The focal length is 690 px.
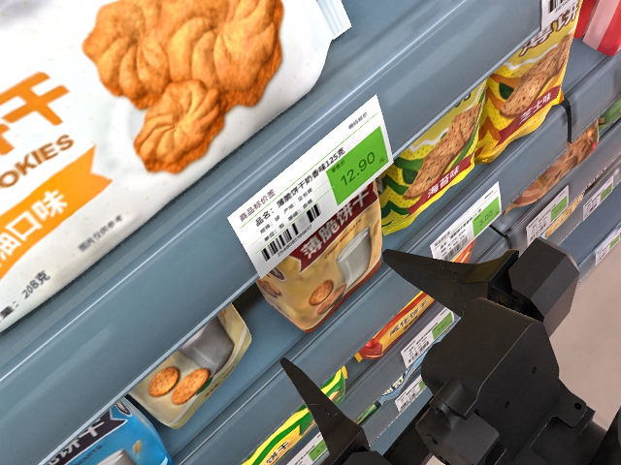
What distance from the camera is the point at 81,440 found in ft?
1.23

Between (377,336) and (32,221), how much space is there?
0.51 meters

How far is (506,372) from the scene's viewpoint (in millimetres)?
283

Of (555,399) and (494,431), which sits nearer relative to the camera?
(494,431)

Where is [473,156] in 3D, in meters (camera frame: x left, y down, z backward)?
(-0.120, -0.056, -0.509)

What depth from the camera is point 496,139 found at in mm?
515

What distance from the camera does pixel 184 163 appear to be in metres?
0.24

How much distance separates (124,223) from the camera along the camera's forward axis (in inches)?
9.30

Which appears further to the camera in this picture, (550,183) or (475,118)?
(550,183)

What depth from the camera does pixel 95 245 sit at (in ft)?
0.76

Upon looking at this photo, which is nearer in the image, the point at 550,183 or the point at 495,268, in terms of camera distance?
the point at 495,268

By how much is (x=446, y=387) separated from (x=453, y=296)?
12.2 centimetres

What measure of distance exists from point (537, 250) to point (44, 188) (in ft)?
0.84

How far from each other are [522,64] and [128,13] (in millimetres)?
328

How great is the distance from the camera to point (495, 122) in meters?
0.50

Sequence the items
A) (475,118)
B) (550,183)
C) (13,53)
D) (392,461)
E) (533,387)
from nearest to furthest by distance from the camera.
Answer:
(13,53) < (533,387) < (392,461) < (475,118) < (550,183)

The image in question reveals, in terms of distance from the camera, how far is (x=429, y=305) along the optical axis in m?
0.75

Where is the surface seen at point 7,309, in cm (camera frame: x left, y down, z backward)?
(9.7, 2.5, -22.2)

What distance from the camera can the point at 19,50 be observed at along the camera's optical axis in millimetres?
187

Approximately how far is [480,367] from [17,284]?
17.7cm

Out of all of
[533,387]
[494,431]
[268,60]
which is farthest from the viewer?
[533,387]

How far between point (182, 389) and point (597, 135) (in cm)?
57.9

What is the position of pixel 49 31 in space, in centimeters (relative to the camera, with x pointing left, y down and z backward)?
(7.2, -5.5, -19.0)
